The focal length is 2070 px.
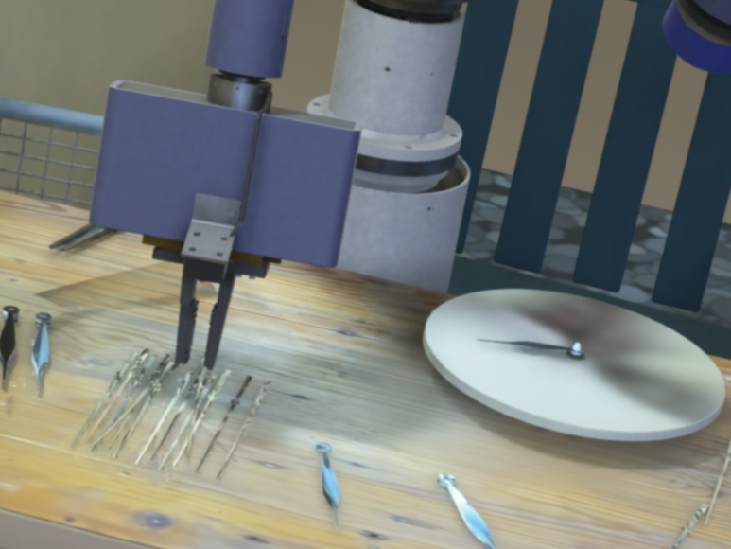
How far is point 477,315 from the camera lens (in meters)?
1.42

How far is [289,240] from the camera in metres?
1.21

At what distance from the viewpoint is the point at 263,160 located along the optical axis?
3.950 ft

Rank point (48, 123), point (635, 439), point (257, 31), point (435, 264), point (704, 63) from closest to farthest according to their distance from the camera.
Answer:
point (257, 31)
point (635, 439)
point (704, 63)
point (435, 264)
point (48, 123)

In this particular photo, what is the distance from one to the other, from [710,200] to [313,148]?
138.0cm

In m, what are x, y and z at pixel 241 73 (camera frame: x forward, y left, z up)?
(1.195, 0.072, 0.116)

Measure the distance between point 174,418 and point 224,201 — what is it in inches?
5.75

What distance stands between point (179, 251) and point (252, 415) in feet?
0.40

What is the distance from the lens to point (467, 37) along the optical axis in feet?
8.27

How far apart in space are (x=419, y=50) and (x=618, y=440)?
50.5cm

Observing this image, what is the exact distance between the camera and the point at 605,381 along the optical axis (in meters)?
1.35

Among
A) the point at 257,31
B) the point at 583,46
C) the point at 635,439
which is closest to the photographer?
the point at 257,31

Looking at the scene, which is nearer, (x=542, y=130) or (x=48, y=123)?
(x=48, y=123)

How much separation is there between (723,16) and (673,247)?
118.4 cm

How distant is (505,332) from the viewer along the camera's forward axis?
55.03 inches

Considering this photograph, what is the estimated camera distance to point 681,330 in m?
2.47

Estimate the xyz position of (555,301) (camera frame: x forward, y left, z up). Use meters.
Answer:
(1.460, -0.134, -0.019)

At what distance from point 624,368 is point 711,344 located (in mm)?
1099

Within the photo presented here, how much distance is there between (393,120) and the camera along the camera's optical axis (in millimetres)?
1718

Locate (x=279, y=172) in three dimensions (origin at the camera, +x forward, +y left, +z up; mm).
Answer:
(1205, 50, 59)

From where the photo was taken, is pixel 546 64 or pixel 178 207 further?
pixel 546 64

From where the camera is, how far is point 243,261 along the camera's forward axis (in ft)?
4.01

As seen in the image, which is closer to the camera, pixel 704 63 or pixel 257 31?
pixel 257 31
